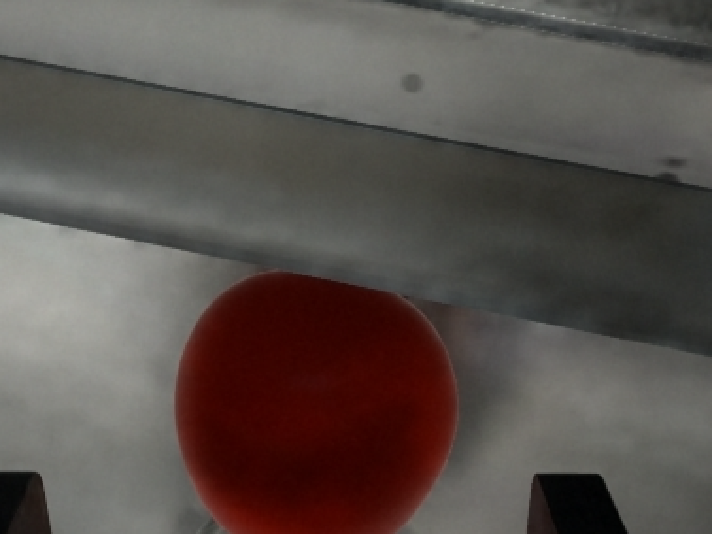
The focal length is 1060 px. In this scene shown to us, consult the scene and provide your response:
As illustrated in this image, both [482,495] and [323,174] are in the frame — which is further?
[482,495]

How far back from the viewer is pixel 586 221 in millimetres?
93

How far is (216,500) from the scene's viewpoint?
0.14 meters

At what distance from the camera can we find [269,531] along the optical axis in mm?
140

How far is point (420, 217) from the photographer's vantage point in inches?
3.74

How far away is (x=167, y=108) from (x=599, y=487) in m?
0.06

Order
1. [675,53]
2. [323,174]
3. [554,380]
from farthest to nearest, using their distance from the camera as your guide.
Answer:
[554,380], [323,174], [675,53]

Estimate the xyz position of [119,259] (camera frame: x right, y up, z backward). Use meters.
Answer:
(-0.038, 0.001, -0.172)

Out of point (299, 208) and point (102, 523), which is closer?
point (299, 208)

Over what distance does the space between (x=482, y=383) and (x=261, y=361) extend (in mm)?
46

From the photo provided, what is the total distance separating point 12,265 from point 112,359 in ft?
0.07

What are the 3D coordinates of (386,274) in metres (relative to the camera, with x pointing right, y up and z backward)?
(0.003, -0.001, -0.096)

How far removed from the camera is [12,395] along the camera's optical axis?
0.18 meters

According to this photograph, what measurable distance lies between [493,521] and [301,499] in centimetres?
5.2

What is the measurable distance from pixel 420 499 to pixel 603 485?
43mm

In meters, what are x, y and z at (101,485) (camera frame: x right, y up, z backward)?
(-0.045, -0.039, -0.184)

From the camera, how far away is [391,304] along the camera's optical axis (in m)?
0.15

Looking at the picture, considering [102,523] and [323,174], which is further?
[102,523]

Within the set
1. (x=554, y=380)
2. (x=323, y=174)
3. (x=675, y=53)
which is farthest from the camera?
(x=554, y=380)

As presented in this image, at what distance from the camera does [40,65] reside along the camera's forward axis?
9.7 cm

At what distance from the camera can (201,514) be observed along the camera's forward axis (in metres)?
0.18

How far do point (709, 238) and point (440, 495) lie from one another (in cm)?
9.4

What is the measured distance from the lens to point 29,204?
9.9cm
